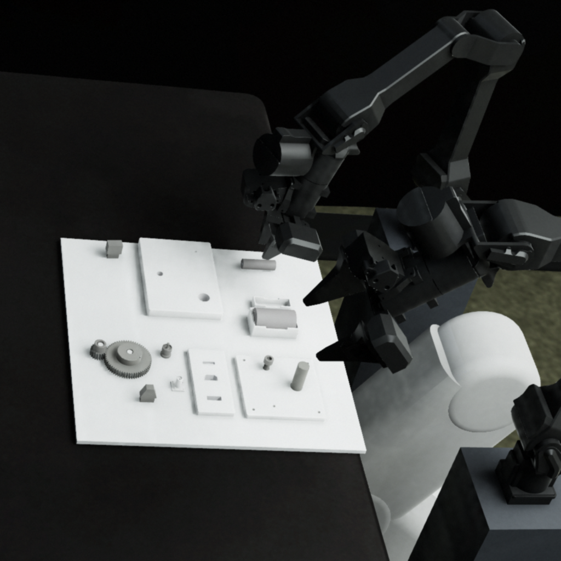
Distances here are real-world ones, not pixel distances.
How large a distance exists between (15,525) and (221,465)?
28.3cm

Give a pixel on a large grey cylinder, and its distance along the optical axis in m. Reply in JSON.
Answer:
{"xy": [270, 319], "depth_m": 2.108}

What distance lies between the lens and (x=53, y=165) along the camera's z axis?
2306mm

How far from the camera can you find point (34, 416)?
1926 millimetres

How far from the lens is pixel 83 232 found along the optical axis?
2.208m

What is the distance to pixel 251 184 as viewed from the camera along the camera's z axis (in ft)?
6.884

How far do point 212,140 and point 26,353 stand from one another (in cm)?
59.2

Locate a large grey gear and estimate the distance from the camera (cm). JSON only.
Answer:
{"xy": [120, 358], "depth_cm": 200.1}

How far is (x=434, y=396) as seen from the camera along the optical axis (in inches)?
86.70

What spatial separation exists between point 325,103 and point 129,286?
14.84 inches

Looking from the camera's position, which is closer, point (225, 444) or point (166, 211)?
point (225, 444)

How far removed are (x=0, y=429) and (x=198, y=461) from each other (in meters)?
0.251

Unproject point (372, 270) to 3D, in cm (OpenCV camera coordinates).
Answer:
(10.0, -1.1, 166.0)

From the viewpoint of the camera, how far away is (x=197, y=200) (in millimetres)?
2323

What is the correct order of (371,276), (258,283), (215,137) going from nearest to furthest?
(371,276) → (258,283) → (215,137)

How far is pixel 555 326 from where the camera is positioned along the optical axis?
355.0 cm

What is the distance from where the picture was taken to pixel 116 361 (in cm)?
200.5

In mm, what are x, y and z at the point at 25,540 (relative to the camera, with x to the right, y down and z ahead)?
(-299, 305, 1780)

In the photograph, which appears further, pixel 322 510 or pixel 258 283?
pixel 258 283
